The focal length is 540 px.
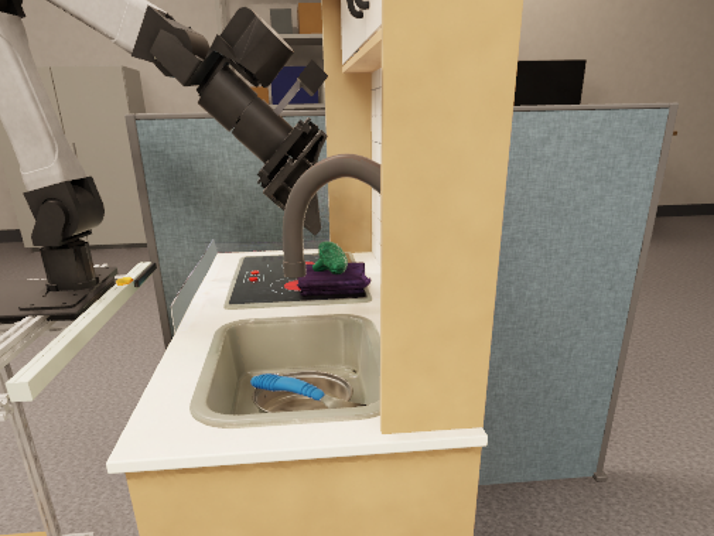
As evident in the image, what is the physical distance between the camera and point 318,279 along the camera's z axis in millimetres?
735

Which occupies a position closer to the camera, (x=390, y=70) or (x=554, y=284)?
(x=390, y=70)

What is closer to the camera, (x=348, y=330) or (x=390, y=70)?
(x=390, y=70)

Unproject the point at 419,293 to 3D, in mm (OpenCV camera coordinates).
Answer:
(43, 21, 373)

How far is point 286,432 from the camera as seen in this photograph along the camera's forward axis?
40.2 cm

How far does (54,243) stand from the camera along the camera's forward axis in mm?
721

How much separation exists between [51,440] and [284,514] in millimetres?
1448

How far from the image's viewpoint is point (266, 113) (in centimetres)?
68.8

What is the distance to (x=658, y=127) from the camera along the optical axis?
1123mm

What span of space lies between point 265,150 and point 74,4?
25.8cm

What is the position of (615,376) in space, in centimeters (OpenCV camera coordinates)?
(61.0, 26.7, 125.4)

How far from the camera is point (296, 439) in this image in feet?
1.287

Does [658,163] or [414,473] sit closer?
[414,473]

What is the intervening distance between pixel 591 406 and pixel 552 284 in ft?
1.118

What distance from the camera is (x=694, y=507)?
121.2 cm

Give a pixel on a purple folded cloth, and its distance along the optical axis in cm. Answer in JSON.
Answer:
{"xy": [348, 280], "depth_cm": 72.5}

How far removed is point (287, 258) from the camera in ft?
1.832

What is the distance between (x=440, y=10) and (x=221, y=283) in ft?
1.845
